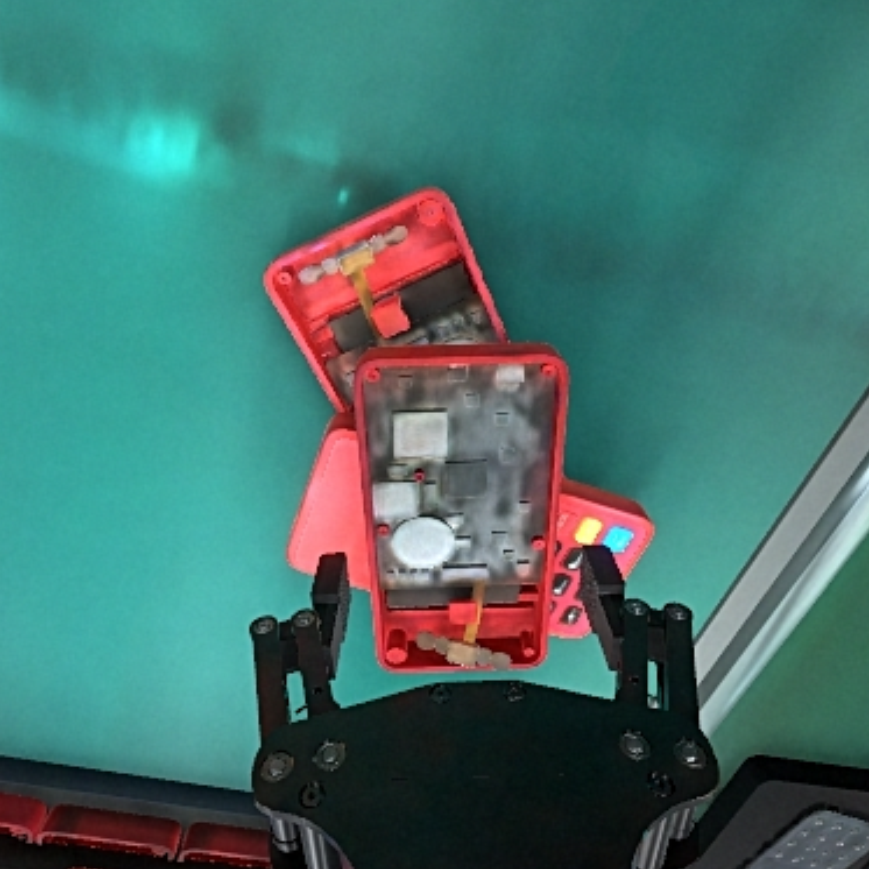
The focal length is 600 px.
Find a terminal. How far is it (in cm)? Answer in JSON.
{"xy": [495, 427], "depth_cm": 18.2}
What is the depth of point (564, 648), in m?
0.278
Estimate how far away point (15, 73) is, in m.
0.168
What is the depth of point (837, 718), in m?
0.321
